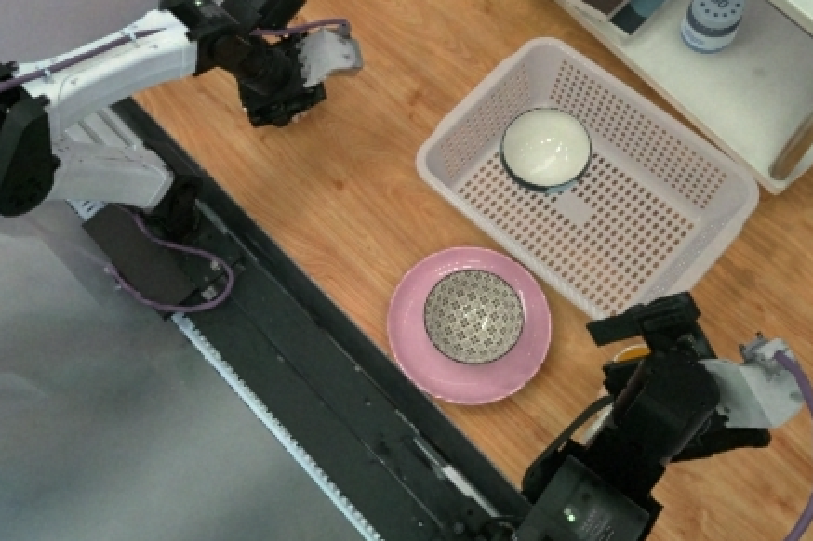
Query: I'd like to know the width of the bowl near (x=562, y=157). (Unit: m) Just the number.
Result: 0.12
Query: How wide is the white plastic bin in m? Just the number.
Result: 0.35
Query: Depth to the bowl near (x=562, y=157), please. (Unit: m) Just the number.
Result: 1.26
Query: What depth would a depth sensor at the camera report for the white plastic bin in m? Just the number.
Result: 1.18
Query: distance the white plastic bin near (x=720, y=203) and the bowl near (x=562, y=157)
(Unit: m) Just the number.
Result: 0.20
